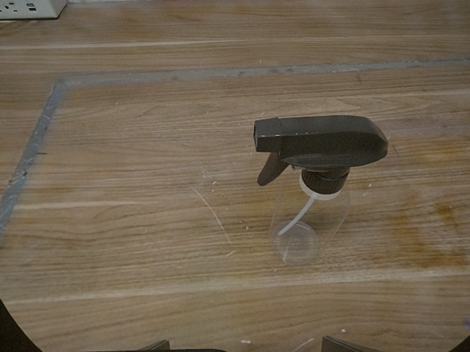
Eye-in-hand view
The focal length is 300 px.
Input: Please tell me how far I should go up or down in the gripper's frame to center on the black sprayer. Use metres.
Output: up by 0.076
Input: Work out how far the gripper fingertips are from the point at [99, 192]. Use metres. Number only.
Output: 0.287
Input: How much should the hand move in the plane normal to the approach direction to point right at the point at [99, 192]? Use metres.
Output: left by 0.171, down by 0.019
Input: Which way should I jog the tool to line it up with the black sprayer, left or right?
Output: right
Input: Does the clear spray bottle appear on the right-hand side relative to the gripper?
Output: yes
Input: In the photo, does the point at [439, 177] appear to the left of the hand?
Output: no
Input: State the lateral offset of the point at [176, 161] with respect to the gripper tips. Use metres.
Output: left by 0.082
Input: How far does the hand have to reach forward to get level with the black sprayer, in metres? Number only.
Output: 0.075
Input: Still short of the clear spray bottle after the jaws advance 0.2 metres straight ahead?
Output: no
